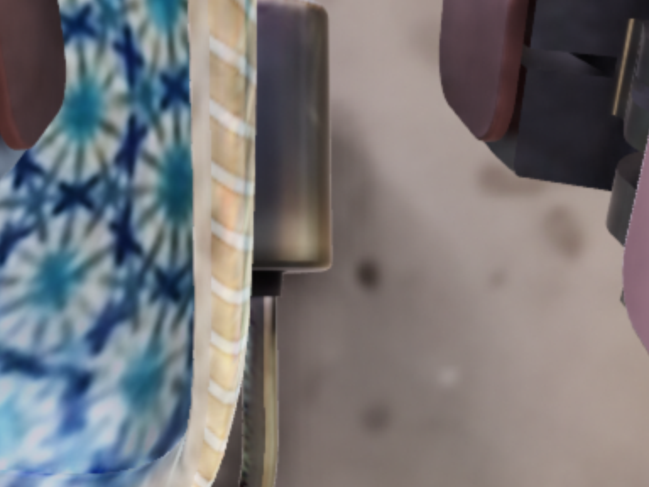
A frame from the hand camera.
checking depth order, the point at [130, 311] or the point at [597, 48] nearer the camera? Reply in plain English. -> Between the point at [597, 48] and the point at [130, 311], the nearer to the camera turns out to be the point at [597, 48].
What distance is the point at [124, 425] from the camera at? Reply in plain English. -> The point at [124, 425] has a depth from the camera of 18.7 cm.
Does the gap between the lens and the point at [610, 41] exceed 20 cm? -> no
